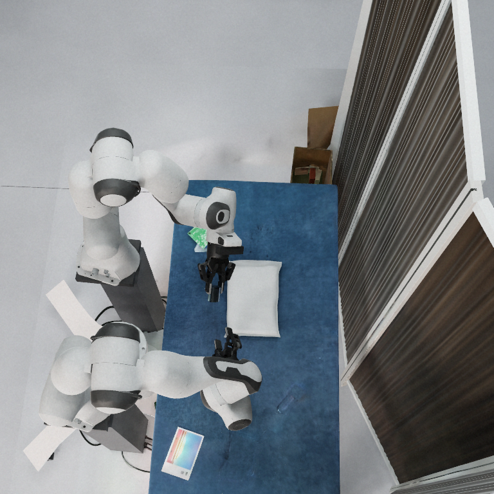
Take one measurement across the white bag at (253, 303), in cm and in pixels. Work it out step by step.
True size ~ 27.1 cm
Edge pixels: (253, 335), (254, 260)
Apparent size = sqrt((254 - 253)**2 + (335 - 260)**2) = 75 px
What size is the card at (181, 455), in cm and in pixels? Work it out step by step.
True size ~ 14.5 cm
Edge pixels: (174, 475), (190, 431)
Apparent size = sqrt((190 - 174)**2 + (475 - 431)**2) = 47 px
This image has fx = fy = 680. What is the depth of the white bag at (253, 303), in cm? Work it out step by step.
Distance from the camera = focal length * true size / apparent size = 680 * 27.1 / 75 = 245.7 cm
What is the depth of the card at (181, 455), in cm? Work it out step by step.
Distance from the camera = focal length * true size / apparent size = 680 * 14.5 / 47 = 209.8 cm
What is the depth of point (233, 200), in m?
2.156
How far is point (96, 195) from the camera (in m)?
1.760
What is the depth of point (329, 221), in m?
2.488
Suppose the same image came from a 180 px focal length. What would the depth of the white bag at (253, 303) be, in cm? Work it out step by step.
Distance from the camera = focal length * true size / apparent size = 180 * 27.1 / 75 = 65.0 cm
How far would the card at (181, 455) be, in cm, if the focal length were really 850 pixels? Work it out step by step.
Distance from the camera = focal length * true size / apparent size = 850 * 14.5 / 47 = 262.2 cm
